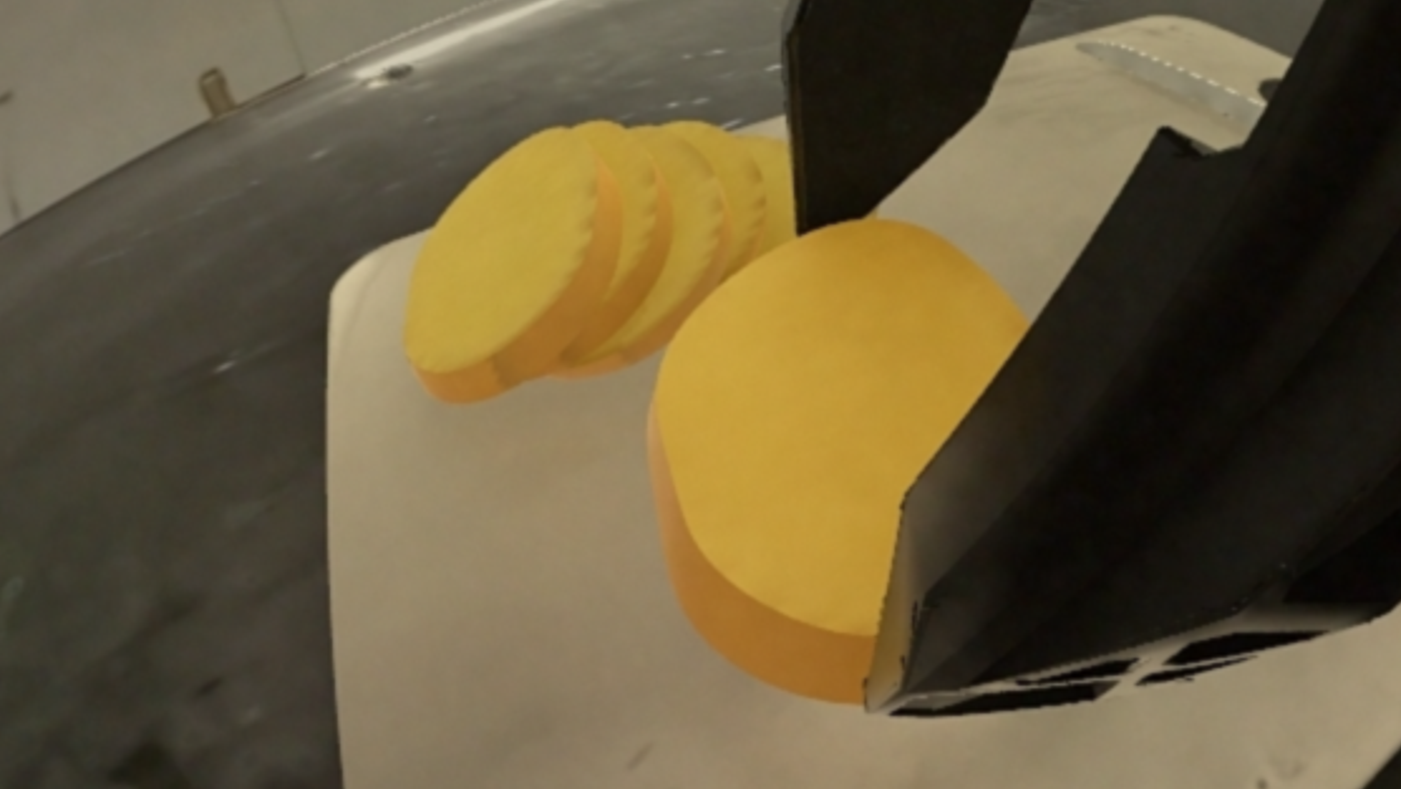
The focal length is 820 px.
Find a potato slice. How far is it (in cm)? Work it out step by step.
Pixel: (480, 308)
Edges: (413, 370), (612, 171)
Span in pixels = √((612 - 413)² + (370 - 171)²) = 281 px
Physical span ≈ 5.3 cm
Distance = focal length × physical span / span in pixels = 820 × 5.3 / 281 = 15.5 cm
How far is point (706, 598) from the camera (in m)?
0.07
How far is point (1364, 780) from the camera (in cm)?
5.6
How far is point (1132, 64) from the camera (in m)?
0.21
